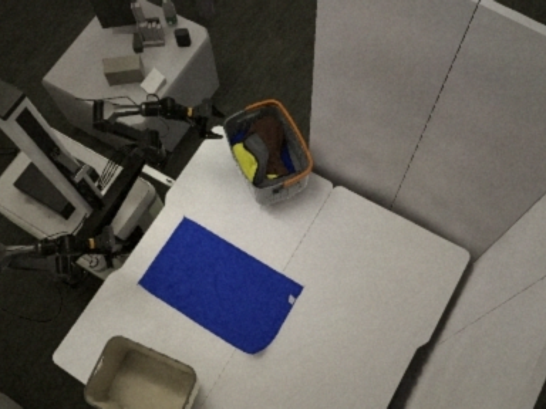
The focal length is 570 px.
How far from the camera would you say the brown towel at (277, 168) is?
2.33 m
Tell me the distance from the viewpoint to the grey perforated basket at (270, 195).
2.28 m
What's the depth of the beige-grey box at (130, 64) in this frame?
2.80 m
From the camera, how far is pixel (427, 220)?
2.33 m
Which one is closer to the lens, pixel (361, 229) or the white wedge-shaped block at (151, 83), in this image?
Pixel (361, 229)
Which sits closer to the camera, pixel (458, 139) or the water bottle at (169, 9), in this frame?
Pixel (458, 139)
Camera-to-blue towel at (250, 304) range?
2.23 m
